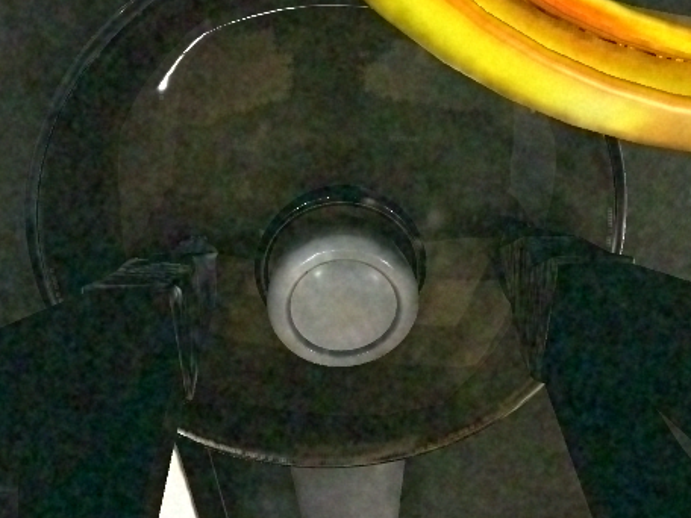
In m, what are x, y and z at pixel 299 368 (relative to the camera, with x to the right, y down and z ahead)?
(-0.009, 0.022, 0.160)

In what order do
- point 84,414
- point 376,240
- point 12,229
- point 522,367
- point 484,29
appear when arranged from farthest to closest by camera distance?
point 12,229 → point 522,367 → point 376,240 → point 84,414 → point 484,29

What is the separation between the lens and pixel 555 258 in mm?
119

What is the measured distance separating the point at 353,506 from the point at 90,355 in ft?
0.410

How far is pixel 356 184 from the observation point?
0.142 metres

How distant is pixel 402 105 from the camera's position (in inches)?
5.40

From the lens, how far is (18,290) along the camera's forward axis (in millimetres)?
202

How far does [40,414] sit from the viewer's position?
0.253 feet

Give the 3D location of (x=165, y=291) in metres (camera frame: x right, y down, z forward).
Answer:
(-0.026, 0.005, 0.117)

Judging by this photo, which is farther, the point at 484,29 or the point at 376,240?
the point at 376,240

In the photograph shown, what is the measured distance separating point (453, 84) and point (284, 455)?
90 millimetres

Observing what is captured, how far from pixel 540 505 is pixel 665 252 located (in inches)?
3.60

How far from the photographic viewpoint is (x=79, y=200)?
0.471ft

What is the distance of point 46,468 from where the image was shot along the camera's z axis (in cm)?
7.8

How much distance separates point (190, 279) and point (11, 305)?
0.099 meters

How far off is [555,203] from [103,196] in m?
0.084

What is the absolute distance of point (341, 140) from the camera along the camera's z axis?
0.455 ft

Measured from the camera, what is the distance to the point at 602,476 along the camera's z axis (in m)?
0.112

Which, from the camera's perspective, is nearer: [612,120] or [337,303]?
[612,120]

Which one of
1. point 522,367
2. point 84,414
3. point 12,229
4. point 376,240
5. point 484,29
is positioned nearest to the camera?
point 484,29

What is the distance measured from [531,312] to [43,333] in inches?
2.96

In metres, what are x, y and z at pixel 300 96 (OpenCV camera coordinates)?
(-0.008, -0.028, 0.136)

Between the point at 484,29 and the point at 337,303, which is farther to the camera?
the point at 337,303
